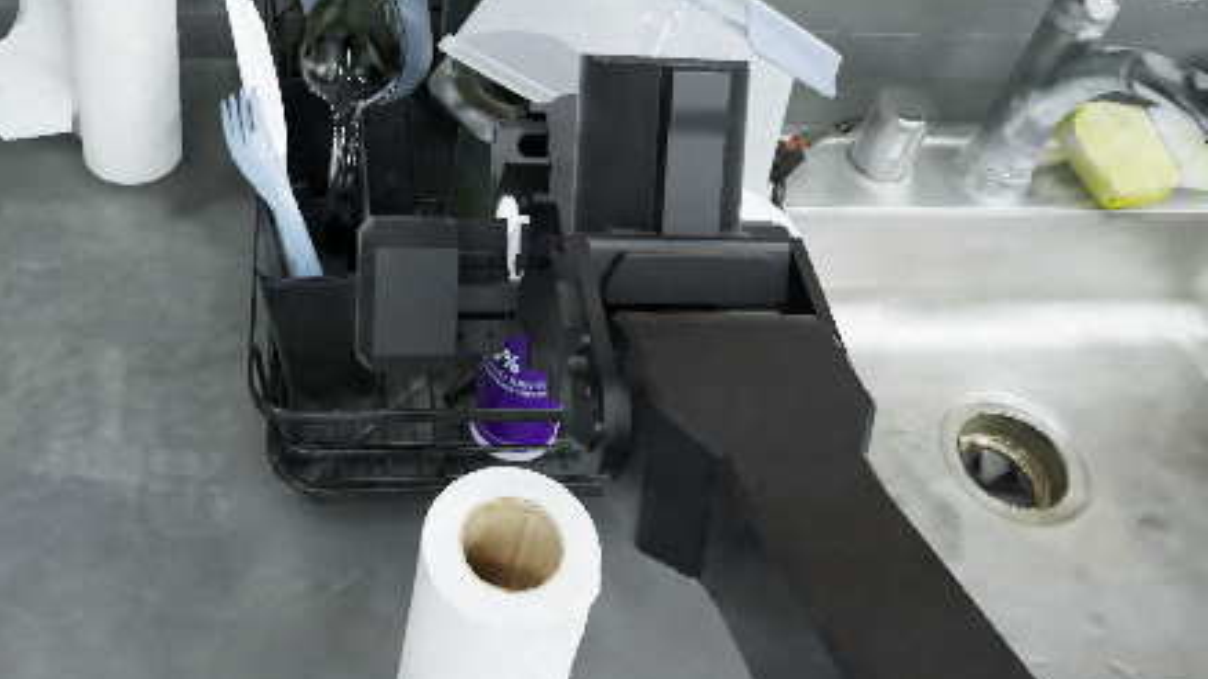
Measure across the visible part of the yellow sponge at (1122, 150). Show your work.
Real size ≈ 7.5 cm
Edges: (1078, 173), (1158, 133)
Size in pixels = sqrt((1158 - 1078)^2 + (173 - 133)^2) = 89 px
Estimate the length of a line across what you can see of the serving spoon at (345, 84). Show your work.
Real size ≈ 5.0 cm
Edges: (303, 84), (396, 84)
Size in pixels = 396 - 303 = 93 px
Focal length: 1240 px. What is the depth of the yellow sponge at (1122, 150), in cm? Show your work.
Depth = focal length * real size / size in pixels = 1240 * 7.5 / 89 = 104.5 cm
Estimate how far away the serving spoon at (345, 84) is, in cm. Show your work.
Depth = focal length * real size / size in pixels = 1240 * 5.0 / 93 = 66.7 cm
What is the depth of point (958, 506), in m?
0.90
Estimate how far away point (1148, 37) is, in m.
1.06
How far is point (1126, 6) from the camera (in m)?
1.03
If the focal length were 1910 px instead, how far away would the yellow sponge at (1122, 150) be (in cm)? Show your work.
Depth = focal length * real size / size in pixels = 1910 * 7.5 / 89 = 161.0 cm
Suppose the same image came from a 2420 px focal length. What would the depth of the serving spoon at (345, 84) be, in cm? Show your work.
Depth = focal length * real size / size in pixels = 2420 * 5.0 / 93 = 130.1 cm
